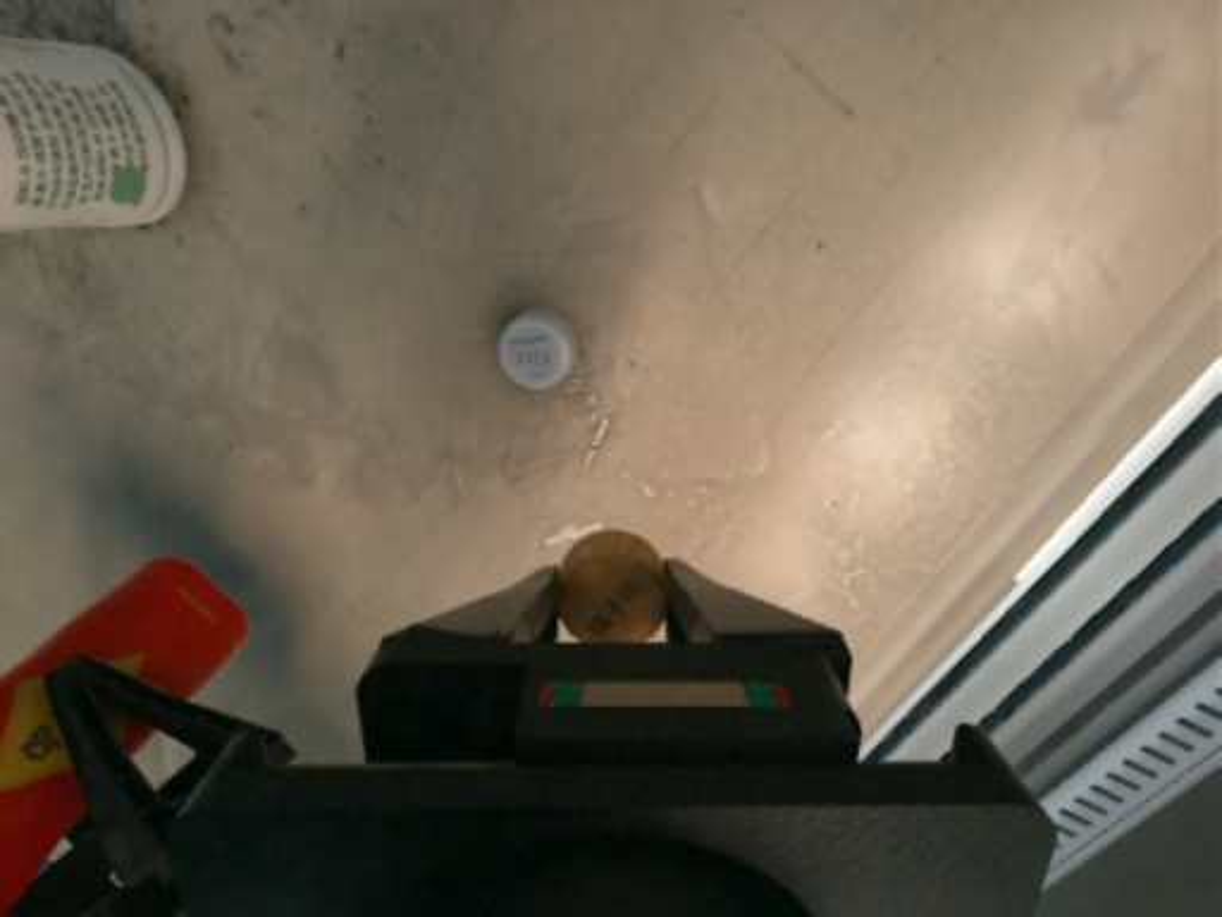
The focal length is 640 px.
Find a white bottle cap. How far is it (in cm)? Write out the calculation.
Pixel: (554, 352)
Edges: (509, 377), (565, 321)
Apparent span = sqrt((565 - 509)^2 + (377 - 321)^2) = 79 px
Real span: about 3.2 cm
Depth = focal length * real span / apparent span = 640 * 3.2 / 79 = 25.9 cm
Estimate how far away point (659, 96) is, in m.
0.225
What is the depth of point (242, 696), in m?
0.405
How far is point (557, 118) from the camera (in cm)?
23.4
